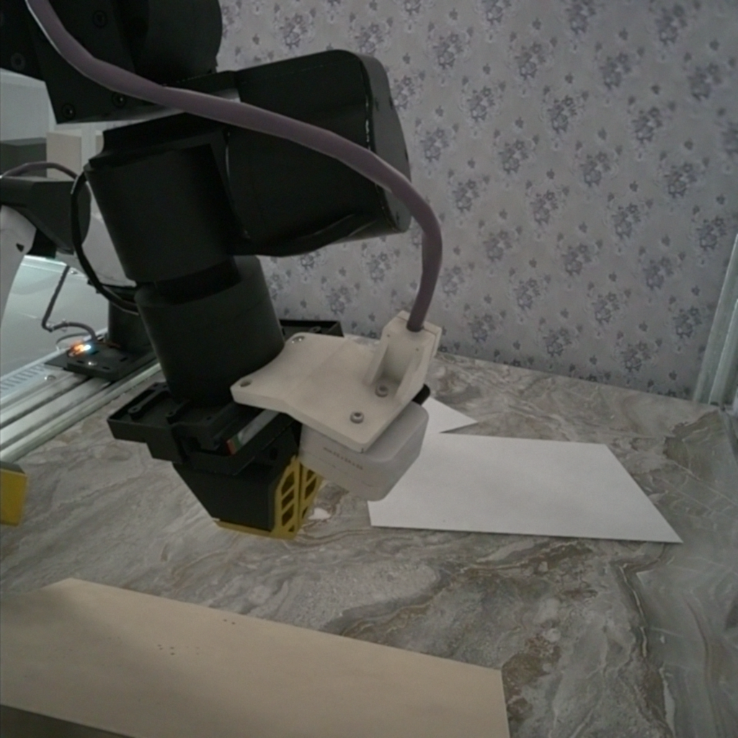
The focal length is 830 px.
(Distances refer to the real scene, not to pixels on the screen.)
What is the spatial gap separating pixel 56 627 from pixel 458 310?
0.897m

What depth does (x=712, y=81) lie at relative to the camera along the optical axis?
1.092 m

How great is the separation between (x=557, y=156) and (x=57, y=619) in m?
0.931

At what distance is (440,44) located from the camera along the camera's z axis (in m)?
1.167

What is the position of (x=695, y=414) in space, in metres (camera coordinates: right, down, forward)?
(0.436, 0.061, 1.111)

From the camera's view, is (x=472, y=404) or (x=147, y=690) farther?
(x=472, y=404)

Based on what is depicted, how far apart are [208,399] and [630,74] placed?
0.956 metres

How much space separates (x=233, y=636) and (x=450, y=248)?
2.738 feet

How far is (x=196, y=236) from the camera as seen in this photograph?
330 mm

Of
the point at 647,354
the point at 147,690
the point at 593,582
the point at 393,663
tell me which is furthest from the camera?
the point at 647,354

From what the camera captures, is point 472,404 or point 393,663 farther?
point 472,404

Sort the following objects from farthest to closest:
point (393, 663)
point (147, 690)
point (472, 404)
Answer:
point (472, 404), point (393, 663), point (147, 690)

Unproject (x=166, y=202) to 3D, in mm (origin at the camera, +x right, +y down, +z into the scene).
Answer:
(-78, -64, 321)

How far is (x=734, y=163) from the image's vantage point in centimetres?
111.4

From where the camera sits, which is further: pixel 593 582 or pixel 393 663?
pixel 593 582

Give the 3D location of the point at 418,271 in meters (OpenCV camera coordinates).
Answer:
(0.076, -0.150, 1.276)

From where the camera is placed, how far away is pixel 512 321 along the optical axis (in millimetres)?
1260

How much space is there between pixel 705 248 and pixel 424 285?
955mm

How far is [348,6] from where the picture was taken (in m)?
1.185

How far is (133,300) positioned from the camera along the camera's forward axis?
1046 mm

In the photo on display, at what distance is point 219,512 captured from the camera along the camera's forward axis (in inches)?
15.74

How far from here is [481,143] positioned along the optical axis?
119.3 centimetres

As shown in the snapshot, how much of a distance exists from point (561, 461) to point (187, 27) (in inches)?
27.60
